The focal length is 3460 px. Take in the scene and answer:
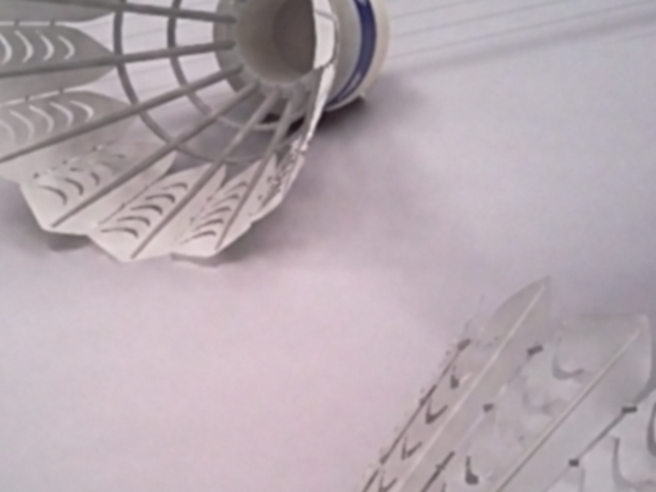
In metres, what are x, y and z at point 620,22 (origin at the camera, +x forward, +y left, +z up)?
(0.595, -0.050, 0.038)

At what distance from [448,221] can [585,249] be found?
0.024 meters

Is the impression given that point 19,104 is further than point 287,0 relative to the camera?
No

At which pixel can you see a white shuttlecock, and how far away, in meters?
[617, 368], 0.315 meters

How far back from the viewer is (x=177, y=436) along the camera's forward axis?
0.445 m

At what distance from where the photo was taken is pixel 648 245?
1.628 feet

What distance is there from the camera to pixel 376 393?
45.3cm

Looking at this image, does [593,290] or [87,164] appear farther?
[87,164]

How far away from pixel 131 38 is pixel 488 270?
13.5 cm

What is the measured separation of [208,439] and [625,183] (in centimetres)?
10.4

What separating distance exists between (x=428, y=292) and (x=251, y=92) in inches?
3.02

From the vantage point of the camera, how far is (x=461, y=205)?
51.7 cm

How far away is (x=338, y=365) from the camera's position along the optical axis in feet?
1.519

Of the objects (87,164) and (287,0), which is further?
(287,0)

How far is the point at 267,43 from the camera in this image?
0.562m

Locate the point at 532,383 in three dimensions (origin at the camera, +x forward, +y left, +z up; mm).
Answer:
(318, -19, -13)

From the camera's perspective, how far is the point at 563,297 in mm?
480

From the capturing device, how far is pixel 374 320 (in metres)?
0.477
